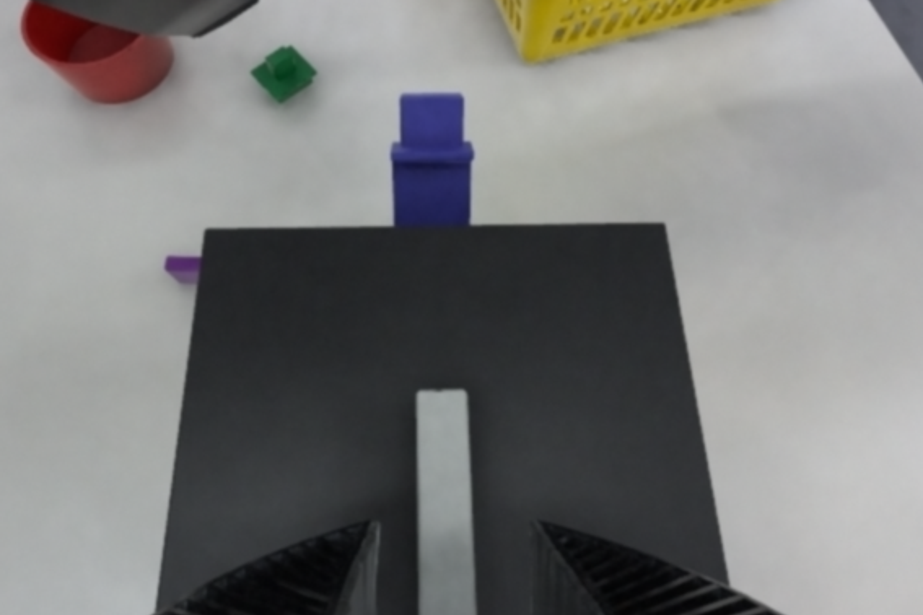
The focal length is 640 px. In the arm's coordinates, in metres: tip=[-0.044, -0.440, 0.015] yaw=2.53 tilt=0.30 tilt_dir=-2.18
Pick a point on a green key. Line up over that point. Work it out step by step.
Green key: at (298, 74)
Where the gripper would land: (452, 580)
Error right in the picture ~ -0.086 m
Error up in the picture ~ 0.263 m
Picture right, in the arm's axes = (cos(yaw), sin(yaw)) = (cos(2.53), sin(2.53)) = (-0.819, 0.574)
Picture up, in the arm's axes = (-sin(yaw), cos(yaw)) = (-0.574, -0.819)
Move = error right * picture right + error up * picture up = -0.086 * (-0.819, 0.574) + 0.263 * (-0.574, -0.819) = (-0.081, -0.265) m
Goal = tip + move = (-0.044, -0.440) + (-0.081, -0.265) = (-0.125, -0.705) m
Distance to move = sqrt((-0.081)**2 + (-0.265)**2) = 0.277 m
Lined up before moving (within 0.02 m)? 0.277 >= 0.02, so no
